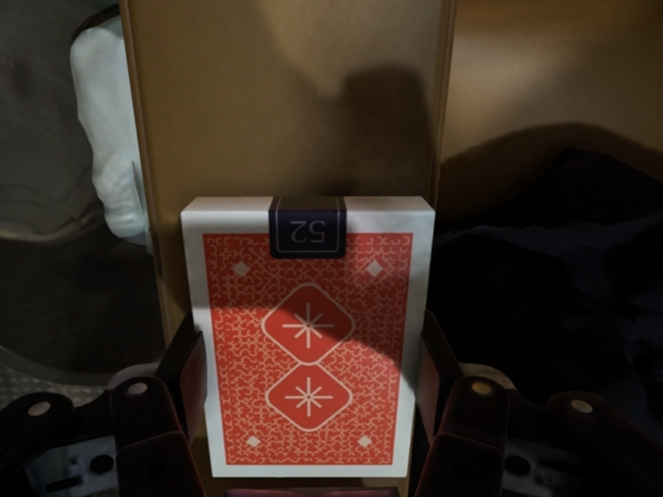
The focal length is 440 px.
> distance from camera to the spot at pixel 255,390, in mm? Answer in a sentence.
Seen from the camera, the spot at pixel 255,390 lies at a depth of 132 mm.
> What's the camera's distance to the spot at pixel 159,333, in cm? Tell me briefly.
The depth of the spot at pixel 159,333 is 61.7 cm.
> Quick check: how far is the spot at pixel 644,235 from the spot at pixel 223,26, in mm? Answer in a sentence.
The spot at pixel 644,235 and the spot at pixel 223,26 sit about 301 mm from each other.
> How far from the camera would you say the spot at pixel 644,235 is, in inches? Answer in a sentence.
The spot at pixel 644,235 appears at a camera distance of 11.9 in.
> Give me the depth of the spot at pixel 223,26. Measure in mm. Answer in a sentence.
Along the camera's viewing axis, the spot at pixel 223,26 is 127 mm out.
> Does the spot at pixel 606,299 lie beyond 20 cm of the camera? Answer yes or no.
yes
